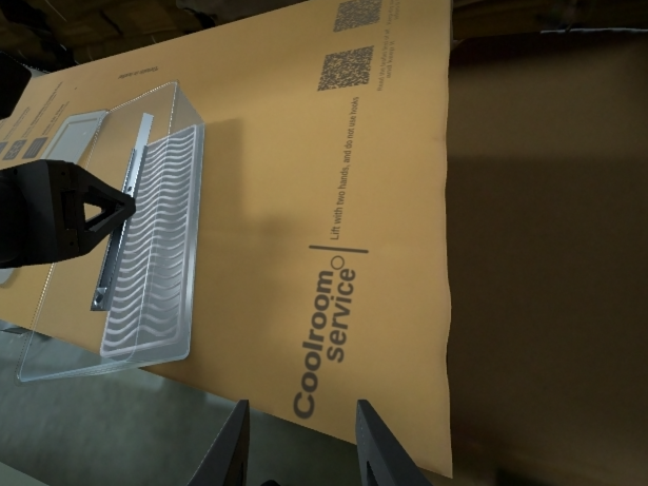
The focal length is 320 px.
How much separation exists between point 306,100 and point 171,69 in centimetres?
28.1

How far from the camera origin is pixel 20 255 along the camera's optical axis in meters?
0.194

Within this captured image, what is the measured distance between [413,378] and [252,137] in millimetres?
264

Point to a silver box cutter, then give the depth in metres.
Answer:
(109,265), 0.279 metres

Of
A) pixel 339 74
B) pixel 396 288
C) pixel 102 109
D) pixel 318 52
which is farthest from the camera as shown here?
pixel 102 109

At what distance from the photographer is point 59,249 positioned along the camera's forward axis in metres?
0.185

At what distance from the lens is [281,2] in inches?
40.45

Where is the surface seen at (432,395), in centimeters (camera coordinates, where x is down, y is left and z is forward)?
(8.3, -5.9, 21.4)

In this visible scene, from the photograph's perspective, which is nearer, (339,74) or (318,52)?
(339,74)

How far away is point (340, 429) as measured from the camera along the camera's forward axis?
0.223m

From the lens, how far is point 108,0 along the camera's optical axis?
1189 millimetres

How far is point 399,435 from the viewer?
8.39 inches

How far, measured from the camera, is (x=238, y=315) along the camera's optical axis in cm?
27.0

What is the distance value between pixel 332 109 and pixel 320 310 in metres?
0.196

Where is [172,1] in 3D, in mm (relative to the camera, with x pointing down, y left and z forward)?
(-1049, 661, 1170)

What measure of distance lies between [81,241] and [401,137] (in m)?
0.264

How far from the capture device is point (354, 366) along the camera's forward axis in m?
0.232

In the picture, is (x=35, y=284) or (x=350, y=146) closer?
(x=350, y=146)

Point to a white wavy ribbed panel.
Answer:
(106, 353)
